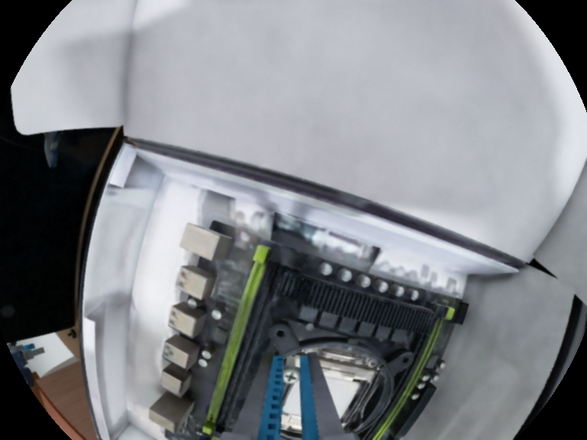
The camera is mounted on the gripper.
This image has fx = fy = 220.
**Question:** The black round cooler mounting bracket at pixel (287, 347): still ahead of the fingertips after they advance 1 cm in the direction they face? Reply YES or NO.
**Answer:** YES

